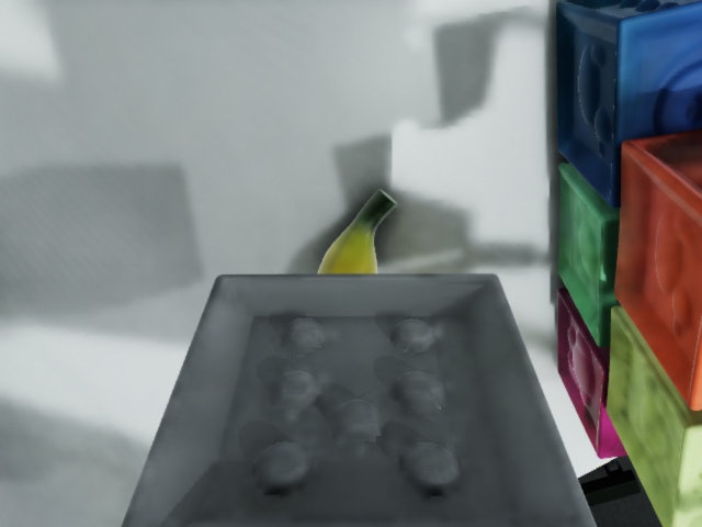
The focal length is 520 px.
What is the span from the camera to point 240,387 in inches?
3.16

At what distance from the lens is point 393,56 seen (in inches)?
7.42

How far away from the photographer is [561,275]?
0.768 feet

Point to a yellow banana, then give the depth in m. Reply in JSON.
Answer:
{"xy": [361, 231], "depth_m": 0.213}

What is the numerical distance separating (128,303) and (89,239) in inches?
1.41

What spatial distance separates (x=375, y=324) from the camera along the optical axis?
0.092 m

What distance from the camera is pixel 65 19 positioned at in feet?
0.596

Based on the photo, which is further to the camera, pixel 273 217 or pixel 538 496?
pixel 273 217

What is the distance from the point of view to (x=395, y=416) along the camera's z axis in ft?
0.247

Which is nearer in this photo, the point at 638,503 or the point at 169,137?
the point at 169,137

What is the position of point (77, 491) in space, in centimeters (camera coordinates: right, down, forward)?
(-17.0, 14.1, 32.5)

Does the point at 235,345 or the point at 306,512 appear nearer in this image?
the point at 306,512

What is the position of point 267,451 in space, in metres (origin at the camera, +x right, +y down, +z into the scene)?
(-0.011, 0.025, 0.069)

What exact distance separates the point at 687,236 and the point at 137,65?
0.183 metres

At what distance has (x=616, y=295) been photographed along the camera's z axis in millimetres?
175

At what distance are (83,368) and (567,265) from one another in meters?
0.242

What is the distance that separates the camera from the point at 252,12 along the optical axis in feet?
0.593

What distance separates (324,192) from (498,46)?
0.085 metres
